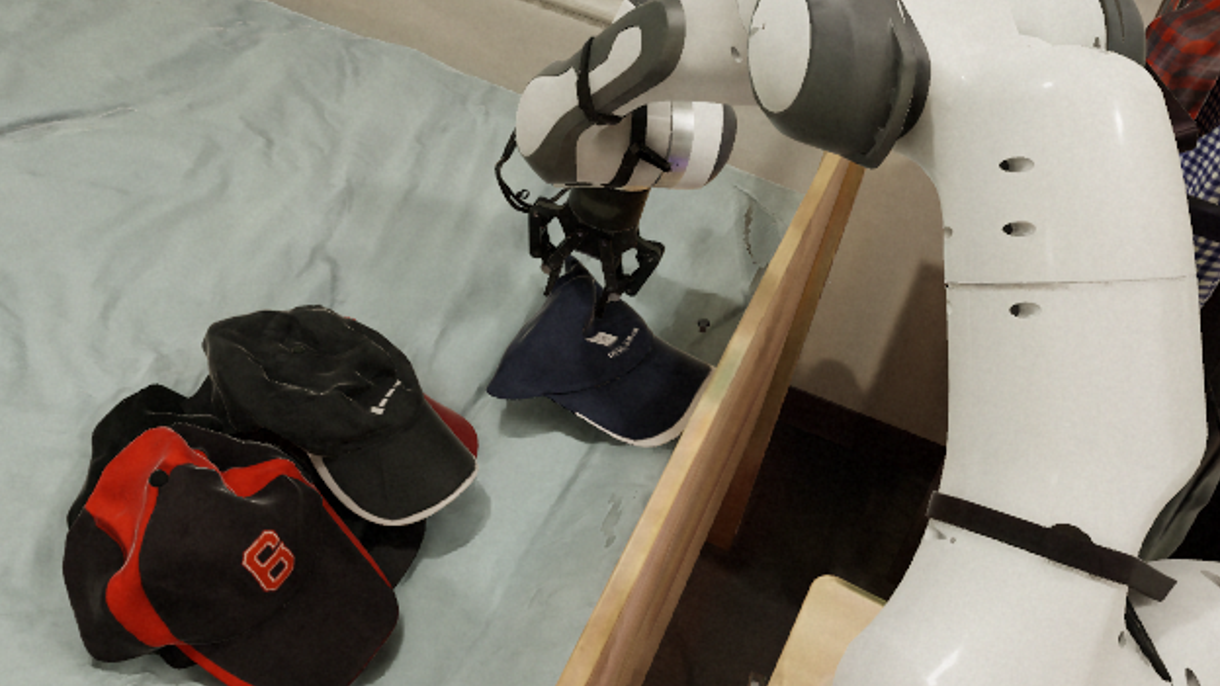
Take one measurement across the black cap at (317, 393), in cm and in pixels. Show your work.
True span ≈ 27.7 cm
Opposite edges: (207, 329), (471, 483)
Span in the image = √((471 - 207)² + (483 - 329)²) = 306 px
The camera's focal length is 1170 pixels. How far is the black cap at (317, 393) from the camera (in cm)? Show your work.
Distance from the camera = focal length · true span / span in the image = 1170 · 27.7 / 306 = 105.9 cm
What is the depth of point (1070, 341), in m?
0.493
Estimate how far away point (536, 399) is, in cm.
120.5
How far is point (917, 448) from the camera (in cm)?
234.9
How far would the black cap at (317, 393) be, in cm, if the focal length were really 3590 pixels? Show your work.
Distance from the camera = focal length · true span / span in the image = 3590 · 27.7 / 306 = 325.0 cm
